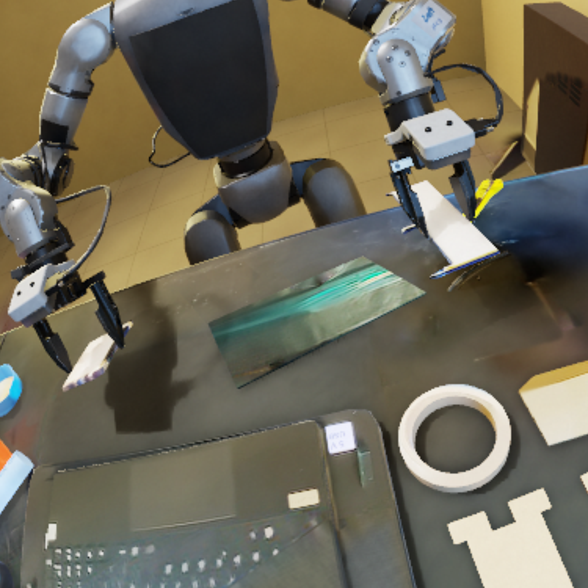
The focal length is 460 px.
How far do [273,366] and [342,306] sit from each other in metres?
0.102

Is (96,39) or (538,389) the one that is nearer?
(538,389)

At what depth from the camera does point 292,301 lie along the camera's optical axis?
0.547m

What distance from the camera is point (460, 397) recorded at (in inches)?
15.14

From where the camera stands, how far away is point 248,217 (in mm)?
809

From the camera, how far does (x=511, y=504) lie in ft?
1.041

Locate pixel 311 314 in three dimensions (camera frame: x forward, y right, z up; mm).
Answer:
(524, 20, -23)

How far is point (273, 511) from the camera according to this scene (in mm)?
361

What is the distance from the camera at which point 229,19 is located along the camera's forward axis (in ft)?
1.697

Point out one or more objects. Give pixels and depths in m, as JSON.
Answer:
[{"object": "white strip", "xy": [444, 228], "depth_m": 0.455}, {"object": "green rectangular panel", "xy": [259, 328], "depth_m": 0.537}]

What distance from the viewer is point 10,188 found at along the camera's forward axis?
1.470 feet

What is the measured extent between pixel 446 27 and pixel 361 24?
0.194 meters

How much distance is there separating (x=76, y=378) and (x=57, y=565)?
0.201m

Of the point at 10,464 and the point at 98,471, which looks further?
the point at 10,464

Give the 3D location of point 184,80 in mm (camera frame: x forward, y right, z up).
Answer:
(568, -160, 279)

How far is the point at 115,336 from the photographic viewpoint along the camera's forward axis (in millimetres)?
500

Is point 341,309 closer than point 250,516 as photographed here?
No

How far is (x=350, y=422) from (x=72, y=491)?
321mm
